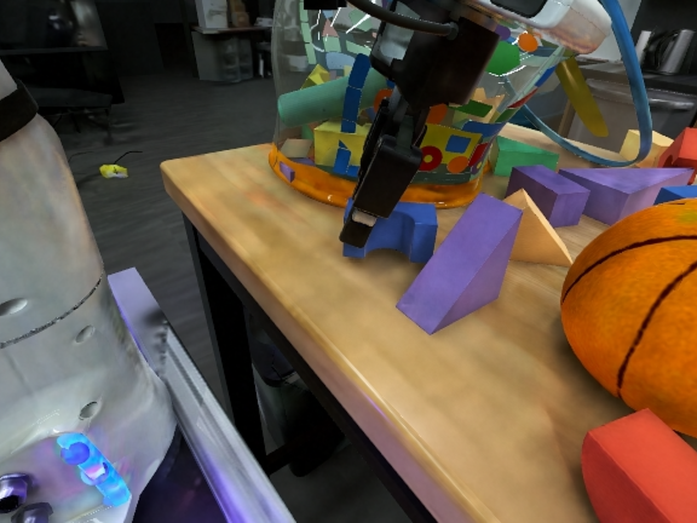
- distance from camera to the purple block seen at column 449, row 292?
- It's roughly 27.4 cm from the lens.
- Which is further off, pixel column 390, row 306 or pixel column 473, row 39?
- Pixel column 390, row 306, I'd say.
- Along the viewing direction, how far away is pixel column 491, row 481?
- 19.1 cm.
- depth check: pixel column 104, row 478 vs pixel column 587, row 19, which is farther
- Pixel column 104, row 478 is the more distant one.
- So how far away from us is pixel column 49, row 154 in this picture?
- About 19.0 cm from the camera.
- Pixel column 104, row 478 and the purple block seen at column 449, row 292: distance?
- About 23.9 cm apart.
